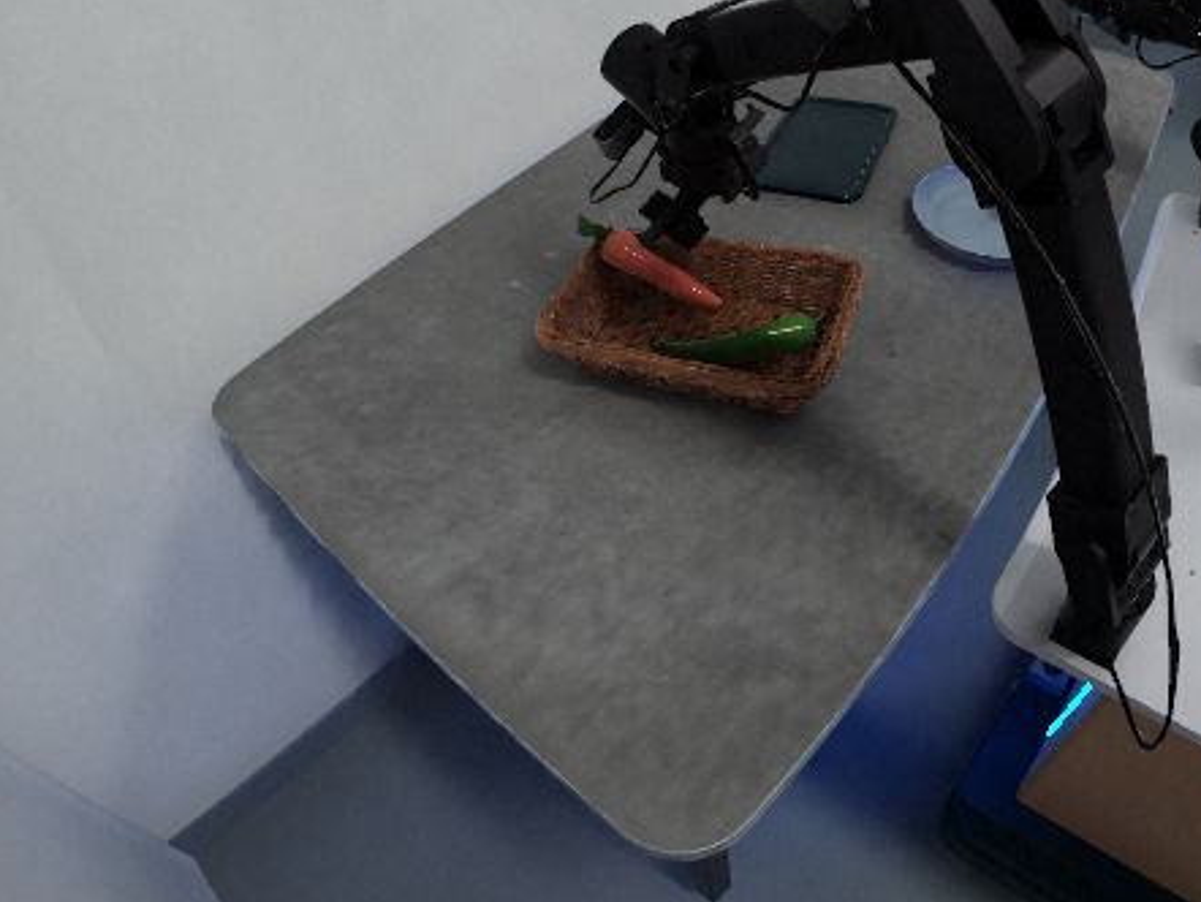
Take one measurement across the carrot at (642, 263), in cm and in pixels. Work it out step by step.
Real size ≈ 15.8 cm
Edges: (578, 217), (701, 306)
Size in the image = √((701 − 578)² + (306 − 217)²) = 152 px
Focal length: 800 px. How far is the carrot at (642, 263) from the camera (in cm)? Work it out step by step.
Depth = focal length × real size / size in the image = 800 × 15.8 / 152 = 83.2 cm
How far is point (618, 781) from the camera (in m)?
0.490
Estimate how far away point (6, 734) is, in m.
0.901
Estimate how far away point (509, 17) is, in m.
1.026
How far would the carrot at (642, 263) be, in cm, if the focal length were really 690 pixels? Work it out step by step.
Depth = focal length × real size / size in the image = 690 × 15.8 / 152 = 71.7 cm
